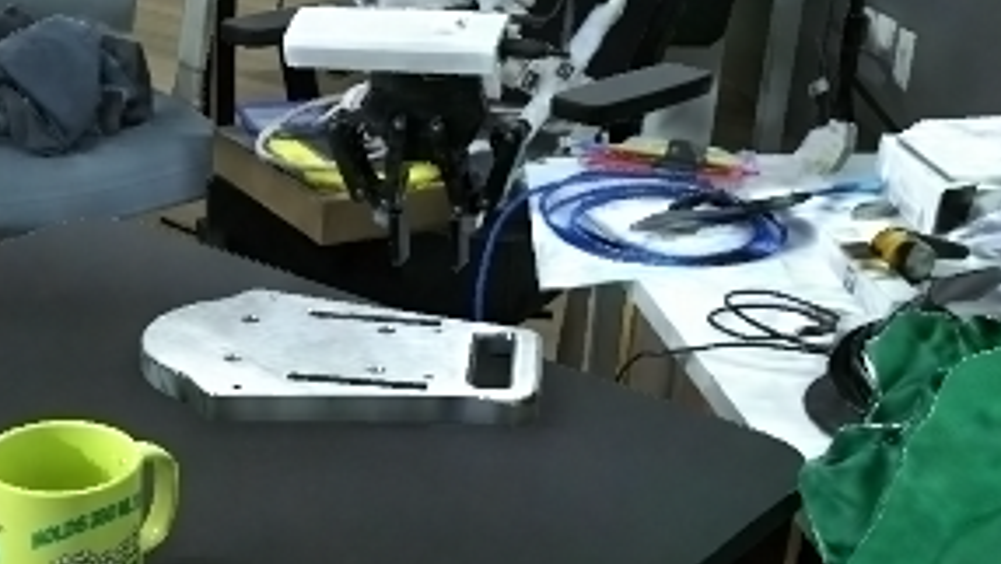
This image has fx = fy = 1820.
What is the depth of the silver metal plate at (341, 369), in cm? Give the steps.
True span ≈ 28.1 cm
Edge pixels: (140, 353), (542, 362)
Span in the image = √((542 - 140)² + (362 - 353)²) = 402 px
Depth = focal length · true span / span in the image = 1820 · 28.1 / 402 = 127.2 cm
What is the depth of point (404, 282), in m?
2.40
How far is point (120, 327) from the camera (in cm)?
136.6
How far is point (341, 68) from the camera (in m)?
1.10
